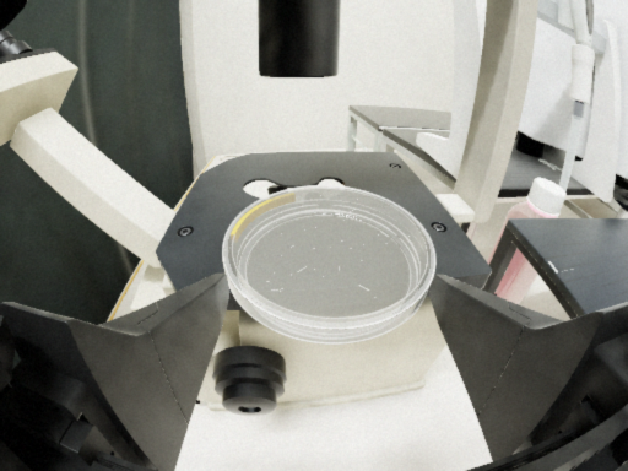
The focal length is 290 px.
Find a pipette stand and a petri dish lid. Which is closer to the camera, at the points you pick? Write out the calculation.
Pipette stand: pixel (604, 135), depth: about 24.0 cm
Petri dish lid: pixel (364, 285), depth: about 10.3 cm
Compare the depths: 10.3 < 24.0
Answer: petri dish lid
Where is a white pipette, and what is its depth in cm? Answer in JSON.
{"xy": [582, 72], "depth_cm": 17.2}
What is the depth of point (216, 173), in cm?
22.1
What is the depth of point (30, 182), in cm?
22.8
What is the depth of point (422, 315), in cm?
16.2
